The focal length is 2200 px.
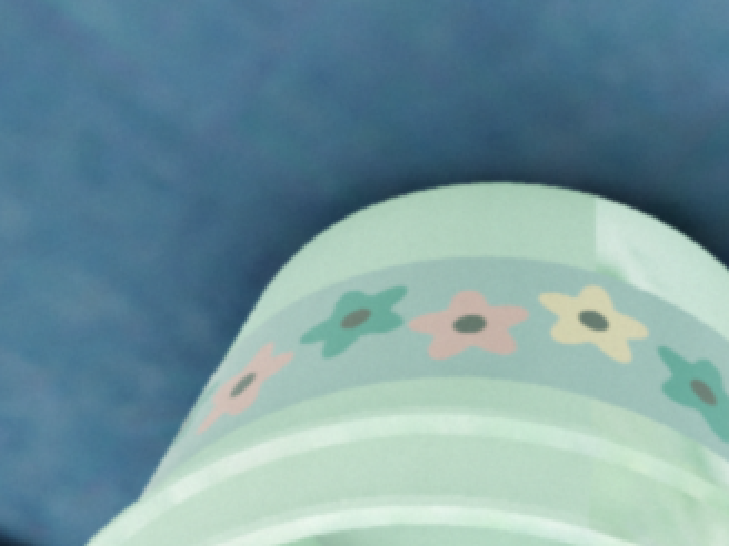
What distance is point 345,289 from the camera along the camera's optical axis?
1.296ft

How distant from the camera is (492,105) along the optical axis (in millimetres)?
415

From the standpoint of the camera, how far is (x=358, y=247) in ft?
1.352

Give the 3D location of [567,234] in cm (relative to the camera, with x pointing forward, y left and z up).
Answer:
(40.4, -3.7, 0.7)

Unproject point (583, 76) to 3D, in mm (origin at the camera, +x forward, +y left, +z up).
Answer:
(410, -41, 37)

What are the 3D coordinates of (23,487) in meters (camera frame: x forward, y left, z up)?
(0.482, 0.073, -0.046)

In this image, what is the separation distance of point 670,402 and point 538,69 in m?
0.078

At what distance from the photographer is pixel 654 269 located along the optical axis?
404 mm

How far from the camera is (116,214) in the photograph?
1.440ft

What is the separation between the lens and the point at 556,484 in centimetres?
32.9

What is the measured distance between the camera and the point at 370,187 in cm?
42.9

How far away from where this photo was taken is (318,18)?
40.9 cm

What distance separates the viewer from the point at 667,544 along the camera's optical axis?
12.89 inches

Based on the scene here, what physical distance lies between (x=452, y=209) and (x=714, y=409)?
0.230 feet
